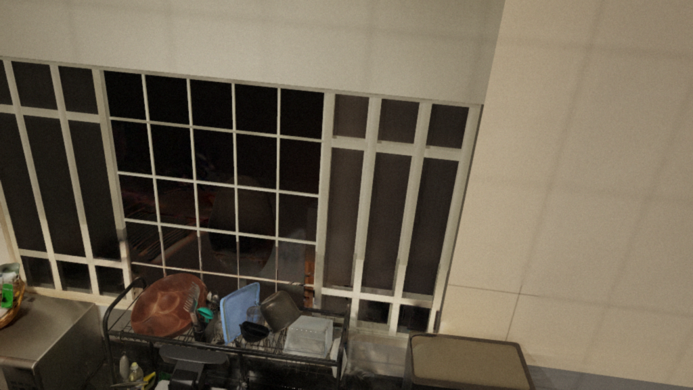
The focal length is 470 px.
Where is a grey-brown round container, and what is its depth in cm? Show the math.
Position in the image: (276, 305)
Edge pixels: (265, 320), (293, 301)
Size in the image = √((293 - 265)² + (320 - 301)²) = 34 px
Actual size ≈ 11.9 cm
Depth = focal length · actual size / size in the image = 470 · 11.9 / 34 = 164.5 cm
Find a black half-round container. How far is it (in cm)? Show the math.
Position in the image: (260, 332)
Edge pixels: (240, 331), (269, 331)
Size in the image = 269 - 240 = 29 px
Actual size ≈ 10.1 cm
Depth = focal length · actual size / size in the image = 470 · 10.1 / 29 = 163.7 cm
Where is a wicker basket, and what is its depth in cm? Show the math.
Position in the image: (20, 291)
Edge pixels: (4, 326), (24, 282)
Size in the image = √((24 - 4)² + (326 - 282)²) = 48 px
Actual size ≈ 18.6 cm
Depth = focal length · actual size / size in the image = 470 · 18.6 / 48 = 182.1 cm
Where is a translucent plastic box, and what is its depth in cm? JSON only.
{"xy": [305, 336], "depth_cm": 162.7}
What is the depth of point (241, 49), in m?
1.51
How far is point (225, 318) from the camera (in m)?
1.64
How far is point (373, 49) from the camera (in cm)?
146.0
